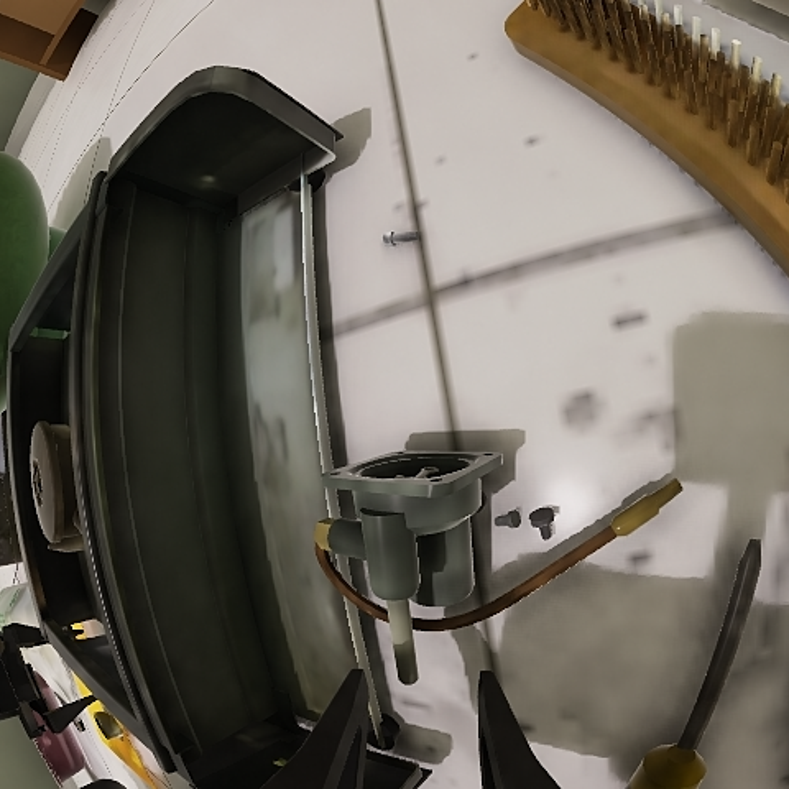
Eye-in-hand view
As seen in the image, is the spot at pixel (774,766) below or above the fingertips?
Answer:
below
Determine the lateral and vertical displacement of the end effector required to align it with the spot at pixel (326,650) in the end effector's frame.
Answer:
4.1 cm to the left; 4.3 cm down
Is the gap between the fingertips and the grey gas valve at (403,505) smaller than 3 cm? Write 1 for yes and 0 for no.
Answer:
0
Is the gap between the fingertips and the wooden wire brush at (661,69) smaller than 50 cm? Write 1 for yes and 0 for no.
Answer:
1
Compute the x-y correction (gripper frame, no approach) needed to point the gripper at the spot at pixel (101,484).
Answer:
10.9 cm to the left; 3.8 cm up
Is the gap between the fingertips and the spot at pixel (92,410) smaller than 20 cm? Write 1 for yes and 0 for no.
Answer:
1
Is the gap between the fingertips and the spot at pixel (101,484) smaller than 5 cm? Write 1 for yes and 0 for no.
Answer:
0
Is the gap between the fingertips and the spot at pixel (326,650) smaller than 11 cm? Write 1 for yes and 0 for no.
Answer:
1
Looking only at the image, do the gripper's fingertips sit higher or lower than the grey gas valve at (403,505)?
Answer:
lower
